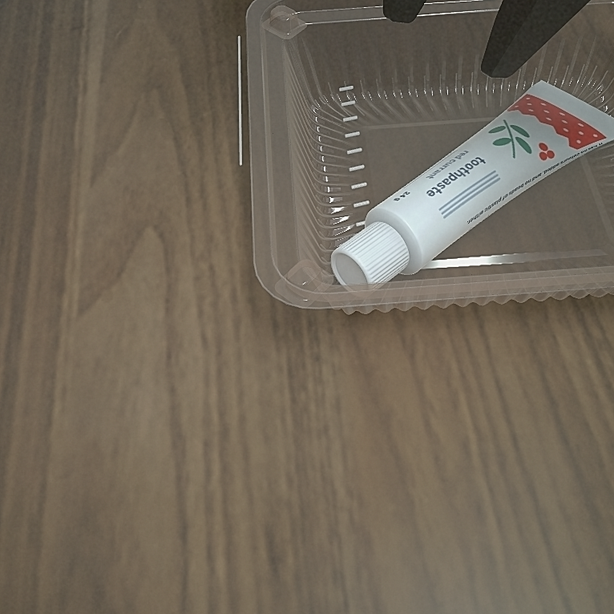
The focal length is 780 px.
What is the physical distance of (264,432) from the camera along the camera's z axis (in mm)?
222

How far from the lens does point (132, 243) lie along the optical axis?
0.864 ft

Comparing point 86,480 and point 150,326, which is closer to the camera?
point 86,480

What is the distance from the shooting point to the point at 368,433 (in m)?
0.221

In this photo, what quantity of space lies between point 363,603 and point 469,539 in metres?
0.032

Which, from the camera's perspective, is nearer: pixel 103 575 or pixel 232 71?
pixel 103 575

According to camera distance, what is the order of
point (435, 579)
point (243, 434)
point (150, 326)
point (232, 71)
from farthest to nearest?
1. point (232, 71)
2. point (150, 326)
3. point (243, 434)
4. point (435, 579)

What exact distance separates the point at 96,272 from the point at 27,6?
6.15 inches

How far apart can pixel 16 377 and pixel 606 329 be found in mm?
178

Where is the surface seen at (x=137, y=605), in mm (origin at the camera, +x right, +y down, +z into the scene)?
(-42, 75, 196)

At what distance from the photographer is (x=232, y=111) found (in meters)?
0.299

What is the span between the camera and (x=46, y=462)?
0.720ft

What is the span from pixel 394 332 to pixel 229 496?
7.0 centimetres

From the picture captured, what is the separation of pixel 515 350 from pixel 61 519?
0.137 meters

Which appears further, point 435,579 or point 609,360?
point 609,360

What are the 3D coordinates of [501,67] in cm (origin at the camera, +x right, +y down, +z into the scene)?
(5.2, -6.5, 21.2)

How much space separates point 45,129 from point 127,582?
176 mm

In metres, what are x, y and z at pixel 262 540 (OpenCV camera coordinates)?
(-0.012, 0.061, 0.205)

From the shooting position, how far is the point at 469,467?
0.214 metres

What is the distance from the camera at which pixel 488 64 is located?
0.211 meters

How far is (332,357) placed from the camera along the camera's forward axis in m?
0.236

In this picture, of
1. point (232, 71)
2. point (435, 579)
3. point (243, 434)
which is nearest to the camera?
point (435, 579)

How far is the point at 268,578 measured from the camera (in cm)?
19.9
